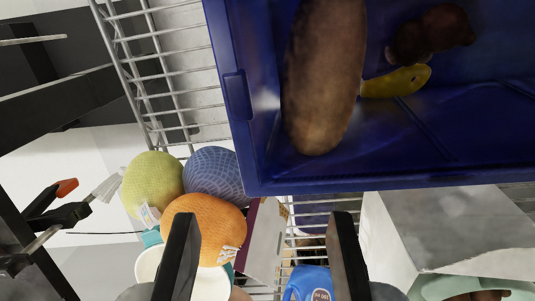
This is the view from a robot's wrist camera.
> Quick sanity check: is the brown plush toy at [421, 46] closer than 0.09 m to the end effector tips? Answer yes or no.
No.
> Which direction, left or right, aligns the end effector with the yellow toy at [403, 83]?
Right.
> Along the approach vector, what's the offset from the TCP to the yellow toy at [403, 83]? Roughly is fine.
0.15 m.
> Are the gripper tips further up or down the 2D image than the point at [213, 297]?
Up.
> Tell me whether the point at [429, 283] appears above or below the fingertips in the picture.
Below.
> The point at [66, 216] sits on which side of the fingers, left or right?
Left.
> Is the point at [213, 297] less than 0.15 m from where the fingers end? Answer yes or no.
No.
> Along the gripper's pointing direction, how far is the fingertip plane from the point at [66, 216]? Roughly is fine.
0.17 m.
